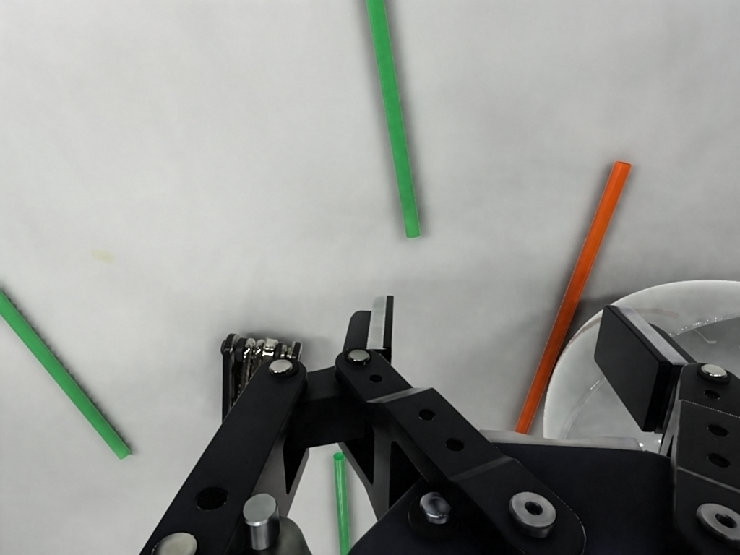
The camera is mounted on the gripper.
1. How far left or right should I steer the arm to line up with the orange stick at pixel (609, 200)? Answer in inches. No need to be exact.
Right: 3 inches
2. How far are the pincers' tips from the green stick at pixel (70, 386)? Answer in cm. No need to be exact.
Roughly 28 centimetres
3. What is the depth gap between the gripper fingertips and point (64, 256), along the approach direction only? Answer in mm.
Roughly 94 millimetres
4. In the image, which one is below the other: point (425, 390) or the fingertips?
Point (425, 390)
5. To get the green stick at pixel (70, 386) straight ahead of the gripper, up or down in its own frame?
Down
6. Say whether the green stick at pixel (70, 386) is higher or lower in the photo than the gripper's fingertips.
Lower
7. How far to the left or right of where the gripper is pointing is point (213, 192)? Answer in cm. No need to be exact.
Left: 13 centimetres
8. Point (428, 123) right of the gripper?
No
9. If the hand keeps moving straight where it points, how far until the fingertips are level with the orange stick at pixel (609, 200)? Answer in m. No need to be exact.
Roughly 0.09 metres
